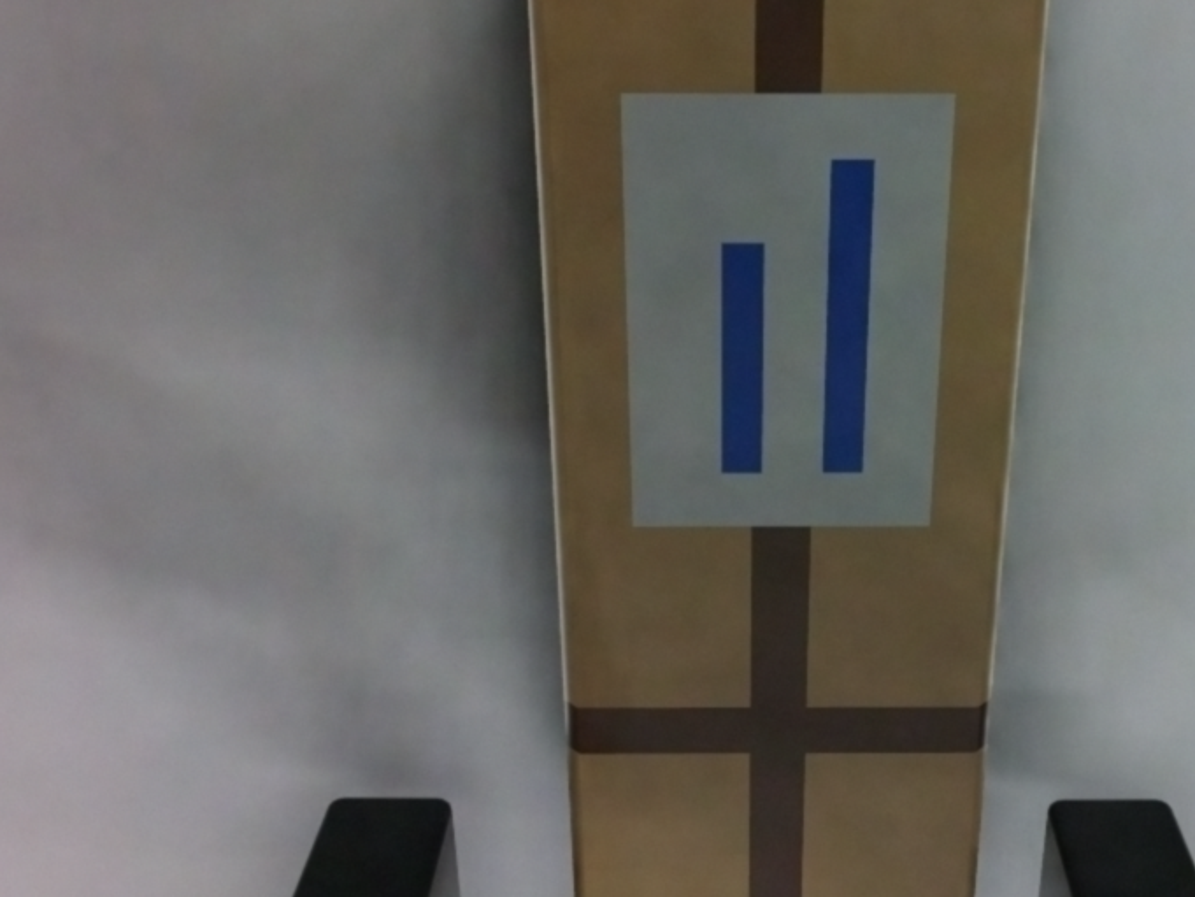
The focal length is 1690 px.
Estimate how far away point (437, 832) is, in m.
0.102
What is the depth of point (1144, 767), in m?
0.121
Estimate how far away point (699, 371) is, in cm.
8.2
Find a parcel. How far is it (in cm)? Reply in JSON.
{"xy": [785, 452], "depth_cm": 8.4}
